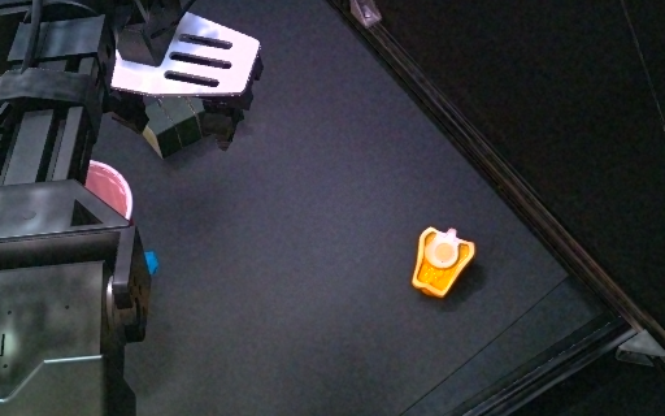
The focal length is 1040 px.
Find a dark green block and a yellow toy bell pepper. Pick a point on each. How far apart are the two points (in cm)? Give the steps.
Dark green block: at (163, 135), depth: about 97.0 cm
Yellow toy bell pepper: at (450, 256), depth: about 89.2 cm
Offset across the image: about 28.0 cm
Depth offset = 97.0 - 89.2 = 7.8 cm
Total distance = sqrt(offset across the image^2 + depth offset^2) = sqrt(28.0^2 + 7.8^2) = 29.1 cm
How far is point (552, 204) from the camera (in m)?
0.93
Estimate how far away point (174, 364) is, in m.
0.88
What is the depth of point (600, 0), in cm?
70.8
